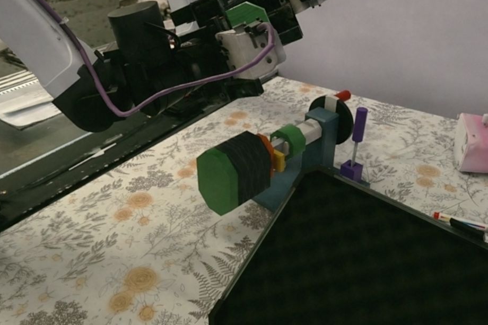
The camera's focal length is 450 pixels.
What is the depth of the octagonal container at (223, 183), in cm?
63.9
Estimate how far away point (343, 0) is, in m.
1.10
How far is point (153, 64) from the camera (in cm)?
49.4
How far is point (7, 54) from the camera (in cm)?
133.7
